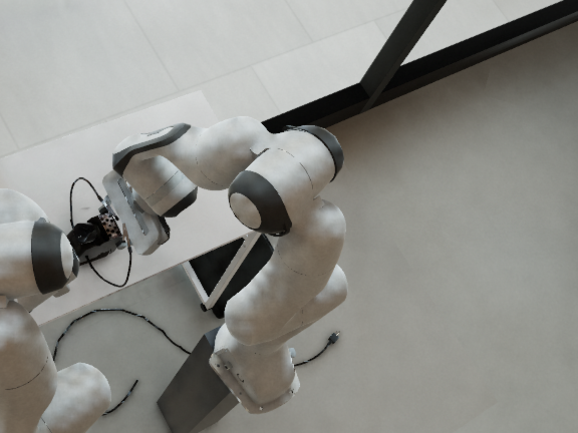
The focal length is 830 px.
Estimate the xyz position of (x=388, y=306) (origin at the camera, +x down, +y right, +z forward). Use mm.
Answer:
(313, 348, 2888)

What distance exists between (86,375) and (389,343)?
5.293 ft

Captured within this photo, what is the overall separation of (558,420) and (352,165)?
1156 mm

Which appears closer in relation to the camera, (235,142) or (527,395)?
(235,142)

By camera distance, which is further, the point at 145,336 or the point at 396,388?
the point at 396,388

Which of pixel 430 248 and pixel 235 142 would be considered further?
pixel 430 248

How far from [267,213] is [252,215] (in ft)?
0.081

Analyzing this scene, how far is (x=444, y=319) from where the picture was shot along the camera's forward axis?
2.930m

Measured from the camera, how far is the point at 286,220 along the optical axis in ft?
4.265

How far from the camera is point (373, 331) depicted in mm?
2832

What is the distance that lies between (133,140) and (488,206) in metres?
1.917

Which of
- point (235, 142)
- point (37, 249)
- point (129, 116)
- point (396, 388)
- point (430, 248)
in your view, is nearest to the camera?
point (37, 249)

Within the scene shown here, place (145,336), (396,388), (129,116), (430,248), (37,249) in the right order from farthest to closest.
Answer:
(430,248) > (396,388) > (145,336) > (129,116) > (37,249)

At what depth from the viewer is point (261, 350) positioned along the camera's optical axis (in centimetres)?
170.6

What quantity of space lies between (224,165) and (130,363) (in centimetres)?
135.2

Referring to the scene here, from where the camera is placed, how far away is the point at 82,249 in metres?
1.781

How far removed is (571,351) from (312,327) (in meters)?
0.990

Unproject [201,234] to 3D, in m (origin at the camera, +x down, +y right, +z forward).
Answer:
(0.042, -0.209, 1.964)

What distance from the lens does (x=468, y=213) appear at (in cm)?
314.6

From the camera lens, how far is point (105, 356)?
2536 millimetres

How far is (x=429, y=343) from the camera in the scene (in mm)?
2875

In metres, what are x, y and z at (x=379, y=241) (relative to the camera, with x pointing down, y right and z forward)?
(0.089, 0.327, 2.985)

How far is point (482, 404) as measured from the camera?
283.7 cm
